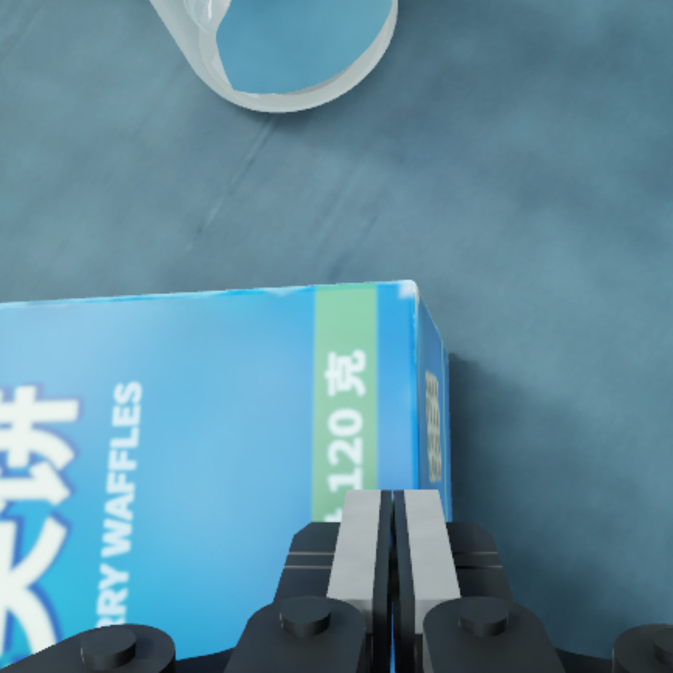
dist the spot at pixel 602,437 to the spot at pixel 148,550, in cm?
~9.9 cm
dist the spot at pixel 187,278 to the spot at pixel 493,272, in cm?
~7.5 cm
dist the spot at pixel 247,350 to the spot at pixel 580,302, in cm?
~8.4 cm
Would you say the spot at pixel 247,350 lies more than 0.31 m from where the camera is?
no
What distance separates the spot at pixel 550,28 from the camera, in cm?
I'd estimate 21.9 cm.
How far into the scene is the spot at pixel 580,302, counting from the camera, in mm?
Close to 199 mm.
